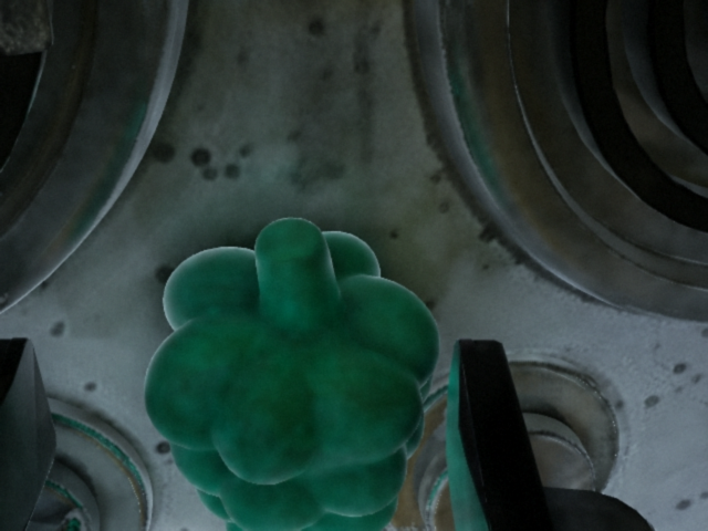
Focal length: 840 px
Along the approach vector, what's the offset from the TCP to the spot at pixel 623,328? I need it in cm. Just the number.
3.4
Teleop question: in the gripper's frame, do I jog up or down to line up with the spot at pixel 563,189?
up
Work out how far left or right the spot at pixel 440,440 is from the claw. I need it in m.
0.032 to the right
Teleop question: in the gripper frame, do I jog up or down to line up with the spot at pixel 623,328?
down
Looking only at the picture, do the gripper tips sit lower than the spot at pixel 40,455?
no
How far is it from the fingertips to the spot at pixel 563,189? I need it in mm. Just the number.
59
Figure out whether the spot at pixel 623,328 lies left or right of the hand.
right
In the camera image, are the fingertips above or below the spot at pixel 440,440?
above
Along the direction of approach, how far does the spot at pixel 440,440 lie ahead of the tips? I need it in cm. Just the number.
2.2
